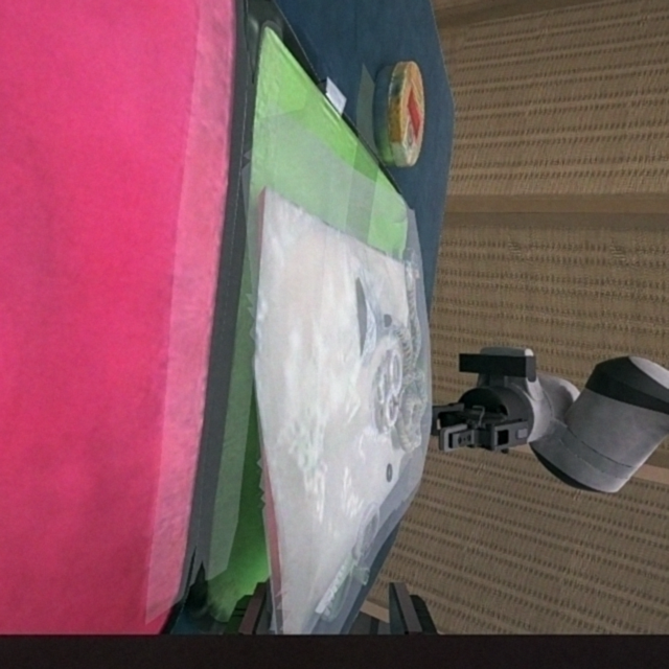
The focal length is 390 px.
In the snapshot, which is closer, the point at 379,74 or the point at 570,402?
the point at 379,74

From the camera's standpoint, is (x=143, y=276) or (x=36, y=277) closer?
(x=36, y=277)

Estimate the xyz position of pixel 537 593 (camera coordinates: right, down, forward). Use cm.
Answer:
(43.0, 54.7, 82.4)

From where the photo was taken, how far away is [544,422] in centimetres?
49.3

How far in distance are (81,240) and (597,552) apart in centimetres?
102.3

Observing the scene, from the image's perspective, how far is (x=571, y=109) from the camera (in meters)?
0.852

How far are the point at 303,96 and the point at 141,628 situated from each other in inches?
9.88

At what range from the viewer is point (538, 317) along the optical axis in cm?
85.0

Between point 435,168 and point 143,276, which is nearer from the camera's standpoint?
point 143,276

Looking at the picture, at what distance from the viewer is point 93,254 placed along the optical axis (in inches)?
4.48

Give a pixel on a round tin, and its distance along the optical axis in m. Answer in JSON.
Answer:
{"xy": [386, 76], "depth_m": 0.299}

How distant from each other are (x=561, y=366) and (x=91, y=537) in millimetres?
903

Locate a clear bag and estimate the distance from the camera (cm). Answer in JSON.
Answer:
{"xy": [329, 506], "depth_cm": 18.5}

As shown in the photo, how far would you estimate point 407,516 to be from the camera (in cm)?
94.1

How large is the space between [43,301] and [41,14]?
0.068 metres

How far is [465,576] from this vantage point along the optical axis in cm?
88.1

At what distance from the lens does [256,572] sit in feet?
0.708

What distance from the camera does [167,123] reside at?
0.128 metres

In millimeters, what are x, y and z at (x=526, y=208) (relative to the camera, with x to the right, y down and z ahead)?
(425, -279, 863)
